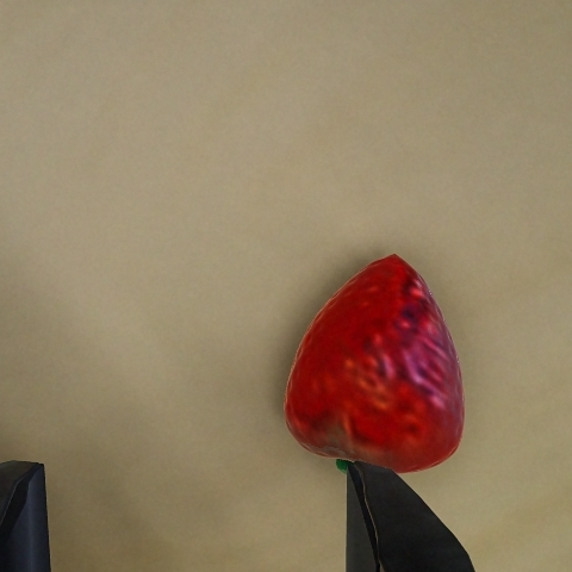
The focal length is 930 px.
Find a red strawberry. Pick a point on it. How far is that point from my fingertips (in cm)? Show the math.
Where the fingertips would meet: pixel (189, 517), depth ≈ 17.0 cm
Red strawberry: pixel (409, 418), depth ≈ 19.3 cm
Ahead = object depth - fingertip depth = 19.3 - 17.0 = 2.3 cm
Right of the fingertips ≈ 4.5 cm
Down from the fingertips ≈ -1.5 cm
Total distance = √(ahead² + right² + down²) = √(2.3² + 4.5² + (-1.5)²) = 5.3 cm
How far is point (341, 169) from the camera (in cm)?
21.8
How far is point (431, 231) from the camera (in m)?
0.223
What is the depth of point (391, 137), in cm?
21.6
